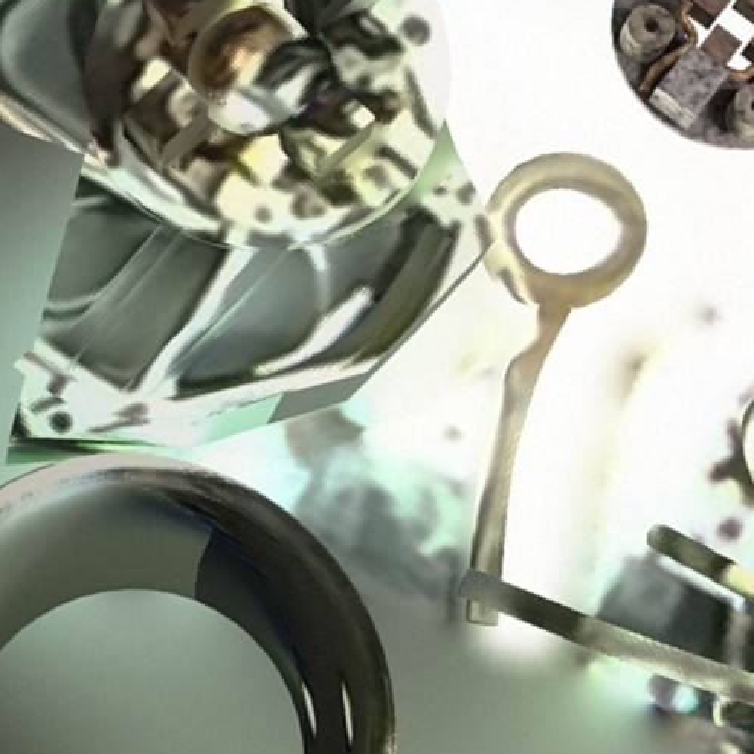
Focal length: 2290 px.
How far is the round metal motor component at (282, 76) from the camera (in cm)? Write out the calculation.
True size ≈ 8.5 cm
Opposite edges: (84, 76), (451, 76)
Apparent size = 451 - 84 = 367 px
Distance = focal length × true size / apparent size = 2290 × 8.5 / 367 = 53.0 cm
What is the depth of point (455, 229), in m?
0.530
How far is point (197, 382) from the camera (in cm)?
50.8
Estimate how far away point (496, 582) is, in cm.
43.9
